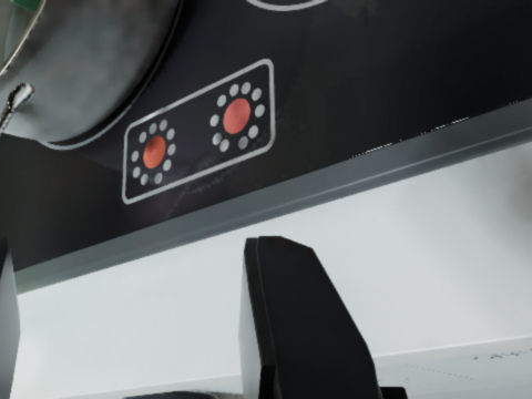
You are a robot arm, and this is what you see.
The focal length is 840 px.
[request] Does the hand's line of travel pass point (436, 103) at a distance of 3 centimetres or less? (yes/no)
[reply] no
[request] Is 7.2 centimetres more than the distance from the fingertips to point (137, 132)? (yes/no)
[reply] no
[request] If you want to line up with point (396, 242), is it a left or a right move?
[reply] right
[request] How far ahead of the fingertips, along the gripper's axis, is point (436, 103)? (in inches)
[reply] 2.0 inches
